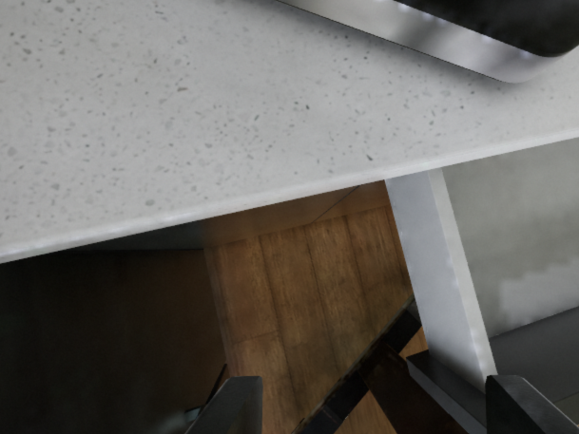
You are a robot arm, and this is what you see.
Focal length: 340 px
d_depth(the spot at (x=233, y=11), the spot at (x=452, y=21)): 37 mm
less depth (the spot at (x=218, y=292) vs the spot at (x=67, y=387)): the spot at (x=67, y=387)
farther one between the spot at (x=144, y=34) and the spot at (x=416, y=283): the spot at (x=416, y=283)
the spot at (x=278, y=156) z-depth: 170 mm
